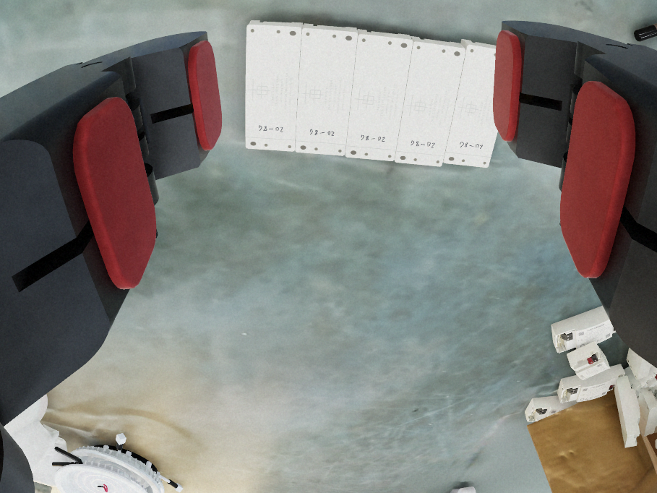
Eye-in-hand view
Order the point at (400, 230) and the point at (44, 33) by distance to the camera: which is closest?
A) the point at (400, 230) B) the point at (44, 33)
B)
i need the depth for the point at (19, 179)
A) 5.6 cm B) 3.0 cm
A)
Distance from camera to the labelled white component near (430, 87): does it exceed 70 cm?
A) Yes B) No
B)
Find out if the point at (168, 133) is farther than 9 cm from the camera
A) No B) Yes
B)
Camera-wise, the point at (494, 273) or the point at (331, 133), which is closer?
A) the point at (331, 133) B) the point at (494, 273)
A)
